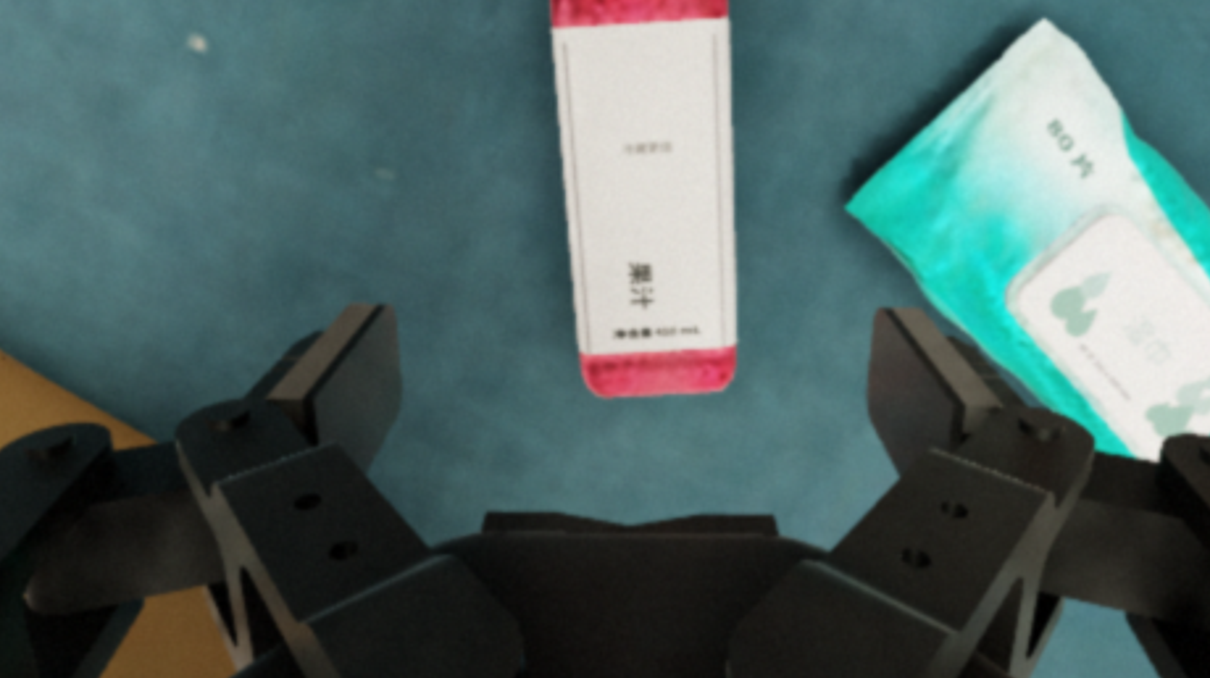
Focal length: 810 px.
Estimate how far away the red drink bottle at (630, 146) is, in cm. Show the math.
True span ≈ 5.3 cm
Endpoints: (563, 149), (730, 143)
Apparent span = √((730 − 563)² + (149 − 143)²) = 167 px
Depth = focal length × true span ÷ apparent span = 810 × 5.3 ÷ 167 = 25.7 cm
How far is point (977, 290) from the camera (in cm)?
28.9
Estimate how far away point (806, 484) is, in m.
0.36
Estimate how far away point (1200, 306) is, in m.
0.28
